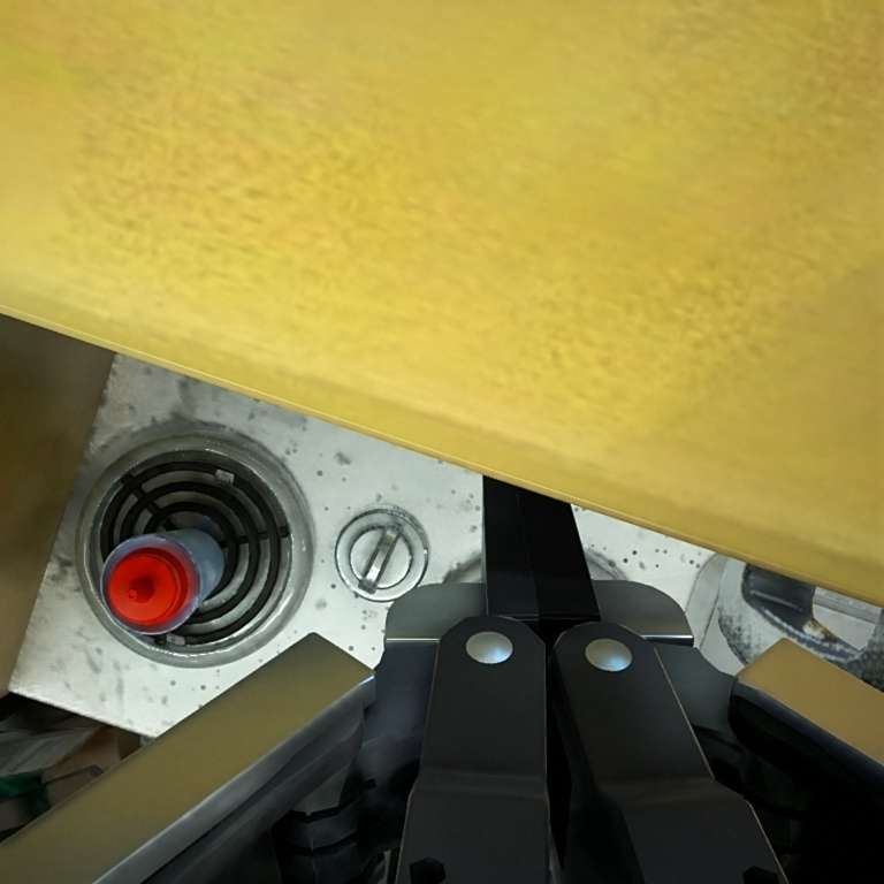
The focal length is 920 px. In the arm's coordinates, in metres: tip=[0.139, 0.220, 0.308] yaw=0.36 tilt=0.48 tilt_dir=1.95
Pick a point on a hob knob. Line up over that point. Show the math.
Hob knob: pixel (383, 557)
Where the gripper would land: (466, 449)
Error right in the image ≈ -0.046 m
Error up in the image ≈ -0.059 m
Image right, in the arm's axes = (cos(yaw), sin(yaw)) = (cos(0.36), sin(0.36)) = (0.936, 0.352)
Image up, in the arm's axes = (-sin(yaw), cos(yaw)) = (-0.352, 0.936)
Move = error right × image right + error up × image up = -0.046 × (0.936, 0.352) + (-0.059) × (-0.352, 0.936) = (-0.022, -0.071) m
New position = tip + move = (0.139, 0.220) + (-0.022, -0.071) = (0.117, 0.149) m
Length of the move = √((-0.022)² + (-0.071)²) = 0.074 m
Already lined up (within 0.02 m)? 0.074 ≥ 0.02, so no
